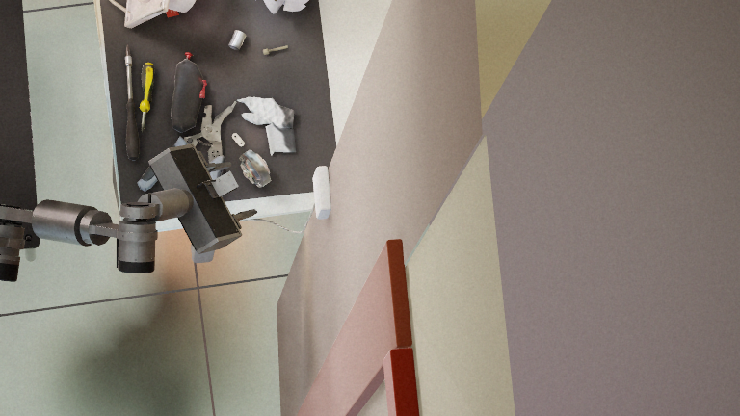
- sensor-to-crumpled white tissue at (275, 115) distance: 4.5m
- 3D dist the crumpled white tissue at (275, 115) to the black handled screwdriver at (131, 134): 0.2m
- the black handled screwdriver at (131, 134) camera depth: 4.5m
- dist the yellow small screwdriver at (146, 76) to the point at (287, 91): 0.2m
